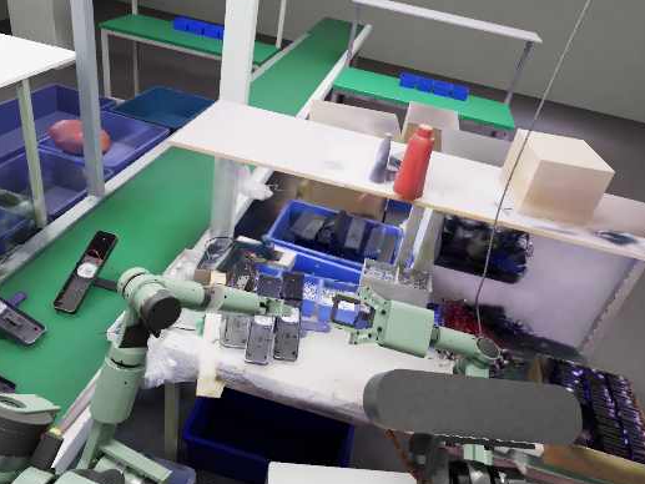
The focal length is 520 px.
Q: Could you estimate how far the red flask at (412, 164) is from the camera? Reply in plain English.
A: Maybe 1.065 m.
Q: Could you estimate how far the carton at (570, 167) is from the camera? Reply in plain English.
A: Maybe 1.065 m.
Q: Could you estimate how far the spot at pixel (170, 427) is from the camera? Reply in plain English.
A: Maybe 1.553 m.
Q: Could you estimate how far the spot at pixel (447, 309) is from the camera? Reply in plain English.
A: Maybe 1.493 m.
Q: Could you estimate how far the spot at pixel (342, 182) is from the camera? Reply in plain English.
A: Maybe 1.114 m.
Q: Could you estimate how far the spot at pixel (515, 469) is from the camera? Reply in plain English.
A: Maybe 0.378 m.
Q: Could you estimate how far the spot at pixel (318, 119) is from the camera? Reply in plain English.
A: About 2.573 m.
